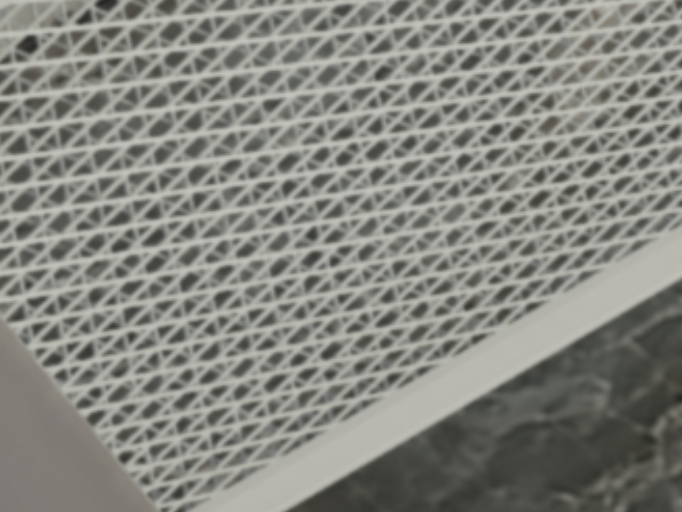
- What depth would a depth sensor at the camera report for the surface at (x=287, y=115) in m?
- The surface at (x=287, y=115) sits about 0.715 meters away.
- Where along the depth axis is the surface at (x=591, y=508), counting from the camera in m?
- About 0.662 meters.
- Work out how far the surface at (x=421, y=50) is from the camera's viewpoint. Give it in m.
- 0.290 meters from the camera.
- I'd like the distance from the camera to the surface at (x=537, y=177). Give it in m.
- Estimated at 0.706 meters.
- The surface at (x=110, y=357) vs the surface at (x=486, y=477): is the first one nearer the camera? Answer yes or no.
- yes
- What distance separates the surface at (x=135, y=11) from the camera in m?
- Roughly 0.729 meters.
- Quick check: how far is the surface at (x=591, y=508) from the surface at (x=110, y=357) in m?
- It comes to 0.376 meters.
